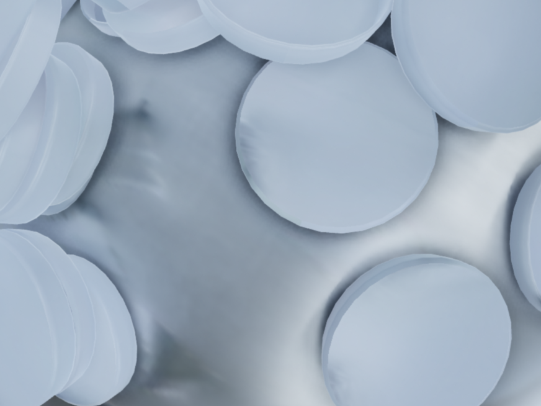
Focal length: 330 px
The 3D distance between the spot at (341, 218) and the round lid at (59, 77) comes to 8.0 cm.
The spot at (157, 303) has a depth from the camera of 9.2 cm.
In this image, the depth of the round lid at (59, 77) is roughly 7.0 cm.
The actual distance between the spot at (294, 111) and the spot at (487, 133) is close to 5.7 cm.
